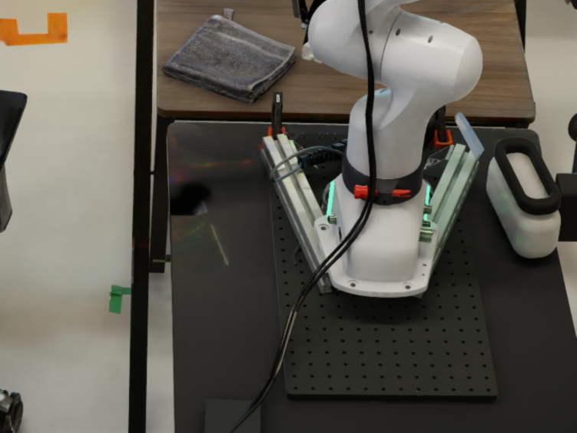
**Question:** What is the maximum extent of the white rounded container, in cm? A rough figure will do. Say it as you would aloud.
**Answer:** nineteen centimetres

**Question:** Let me know the depth of the gray towel. Give it in cm. A rough figure will do. Say it as you would aloud.
**Answer:** four hundred fifty-one centimetres

**Question:** Estimate how far the gray towel at x=219, y=49 lies from the white rounded container at x=538, y=194 in the physical scene. Give it in cm. A rough figure will do. Say it as you would aloud.
**Answer:** seventy centimetres

